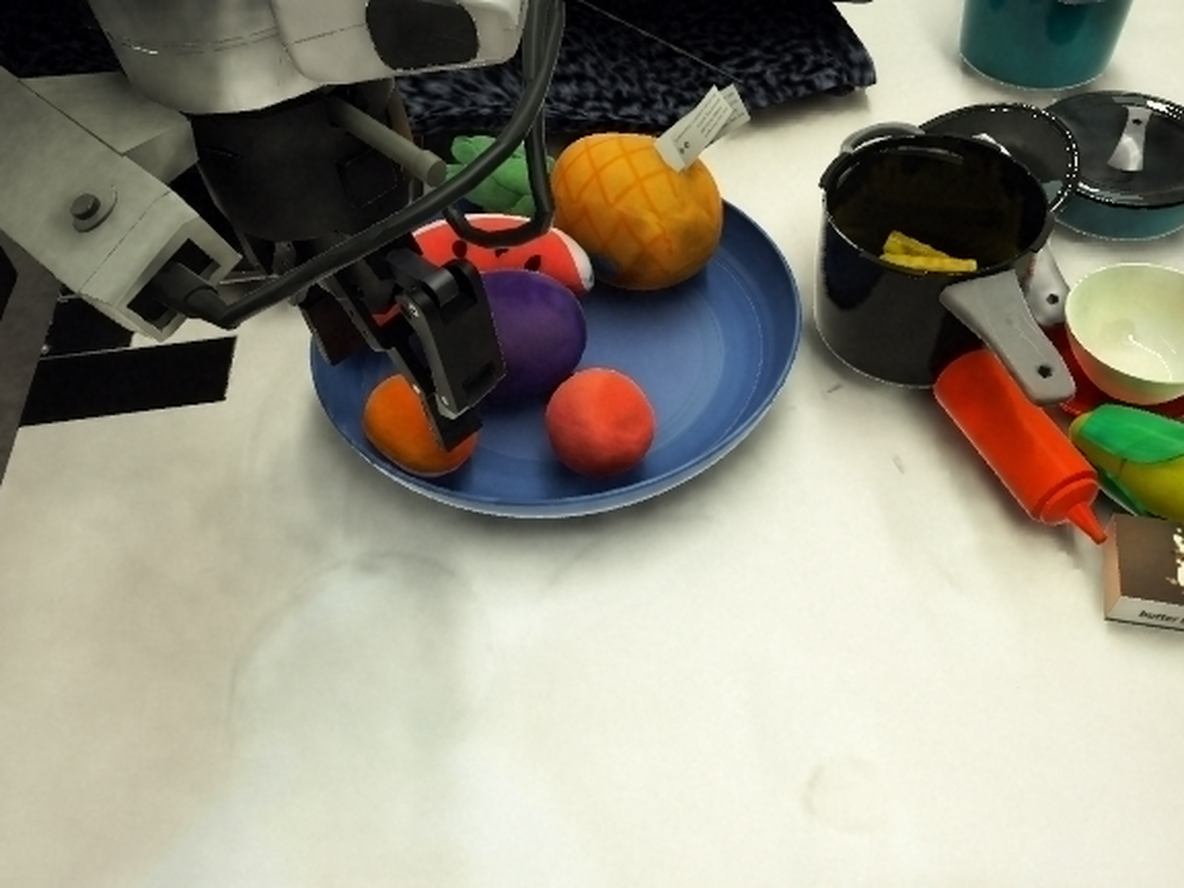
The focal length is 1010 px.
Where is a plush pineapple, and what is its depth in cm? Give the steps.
Pixel: (654, 190)
Opposite edges: (636, 133), (693, 275)
Apparent size = sqrt((693 - 636)**2 + (275 - 133)**2) = 153 px
Physical size ~ 7.9 cm
Distance from the camera = focal length * physical size / apparent size = 1010 * 7.9 / 153 = 52.2 cm
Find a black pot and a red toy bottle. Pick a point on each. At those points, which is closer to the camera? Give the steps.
Black pot: at (967, 202), depth ~ 55.0 cm
Red toy bottle: at (1018, 459), depth ~ 45.9 cm
Compare the depths: 45.9 < 55.0
Closer: red toy bottle
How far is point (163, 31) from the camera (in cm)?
28.1
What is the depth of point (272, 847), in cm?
38.7
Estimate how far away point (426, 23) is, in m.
0.29
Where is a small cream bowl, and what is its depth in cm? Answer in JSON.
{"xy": [1150, 309], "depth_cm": 52.8}
